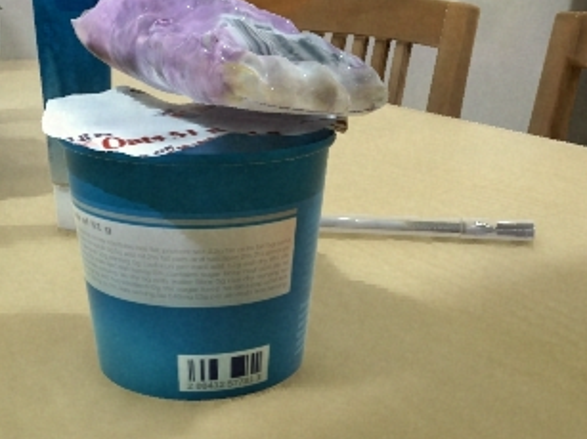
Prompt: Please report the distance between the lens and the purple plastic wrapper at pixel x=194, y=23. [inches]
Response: 10.3

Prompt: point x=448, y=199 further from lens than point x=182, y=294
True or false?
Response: true

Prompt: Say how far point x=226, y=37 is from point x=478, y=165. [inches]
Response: 16.0

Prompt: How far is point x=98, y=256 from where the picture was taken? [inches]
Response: 10.3

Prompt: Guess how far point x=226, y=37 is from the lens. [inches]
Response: 9.7

